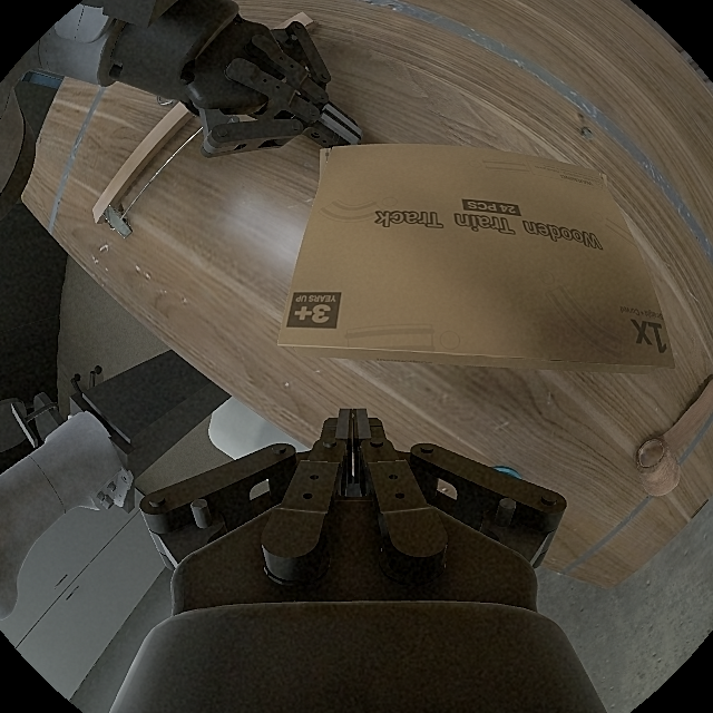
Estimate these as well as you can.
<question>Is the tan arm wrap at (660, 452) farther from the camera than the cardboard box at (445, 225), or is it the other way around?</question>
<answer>the tan arm wrap</answer>
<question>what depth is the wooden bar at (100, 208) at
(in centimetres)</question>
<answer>~27.0 cm</answer>
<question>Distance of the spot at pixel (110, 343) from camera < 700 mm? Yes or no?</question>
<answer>no</answer>
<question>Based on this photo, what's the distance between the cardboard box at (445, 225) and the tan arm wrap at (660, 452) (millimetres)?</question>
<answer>~397 mm</answer>
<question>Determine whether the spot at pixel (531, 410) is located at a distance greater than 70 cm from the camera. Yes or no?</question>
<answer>no</answer>
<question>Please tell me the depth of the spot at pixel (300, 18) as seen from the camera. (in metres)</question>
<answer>~0.174 m</answer>
